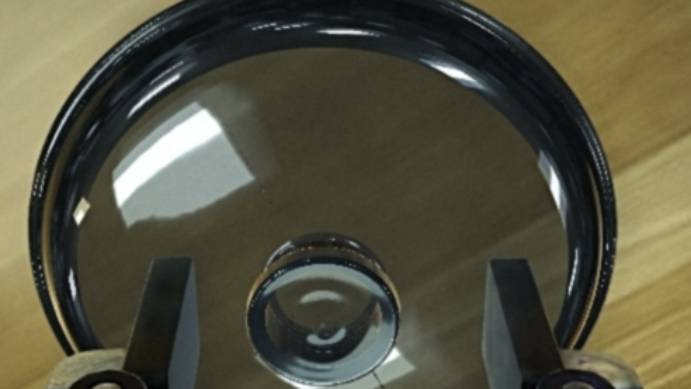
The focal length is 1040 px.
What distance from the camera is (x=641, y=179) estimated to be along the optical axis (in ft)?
0.711

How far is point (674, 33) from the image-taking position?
203mm

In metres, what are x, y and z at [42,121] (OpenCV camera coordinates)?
(-0.061, -0.015, 0.208)

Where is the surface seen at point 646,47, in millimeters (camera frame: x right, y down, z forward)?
(59, -29, 204)

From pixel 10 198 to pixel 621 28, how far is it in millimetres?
128

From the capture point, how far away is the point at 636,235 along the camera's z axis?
0.730ft

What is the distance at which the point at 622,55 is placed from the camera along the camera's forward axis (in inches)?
8.06

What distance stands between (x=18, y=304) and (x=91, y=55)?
61 millimetres

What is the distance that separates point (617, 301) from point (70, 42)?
0.419 feet

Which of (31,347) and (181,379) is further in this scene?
(31,347)

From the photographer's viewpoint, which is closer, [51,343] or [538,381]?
[538,381]

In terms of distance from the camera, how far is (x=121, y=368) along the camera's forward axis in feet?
0.533

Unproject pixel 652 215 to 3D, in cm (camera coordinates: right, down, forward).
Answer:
(6.5, 0.4, 22.1)

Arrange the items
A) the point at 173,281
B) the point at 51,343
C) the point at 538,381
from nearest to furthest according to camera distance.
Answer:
the point at 538,381
the point at 173,281
the point at 51,343

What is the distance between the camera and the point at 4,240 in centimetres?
22.0

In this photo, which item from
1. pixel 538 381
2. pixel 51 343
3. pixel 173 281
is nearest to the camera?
pixel 538 381

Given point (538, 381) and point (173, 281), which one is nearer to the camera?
point (538, 381)

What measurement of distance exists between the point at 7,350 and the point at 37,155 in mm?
49

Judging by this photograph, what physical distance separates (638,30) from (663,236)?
4.7 centimetres

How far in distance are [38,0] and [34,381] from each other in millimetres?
89

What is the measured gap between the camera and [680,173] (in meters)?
0.216

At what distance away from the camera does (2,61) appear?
20.3 cm

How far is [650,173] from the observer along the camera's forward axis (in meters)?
0.216
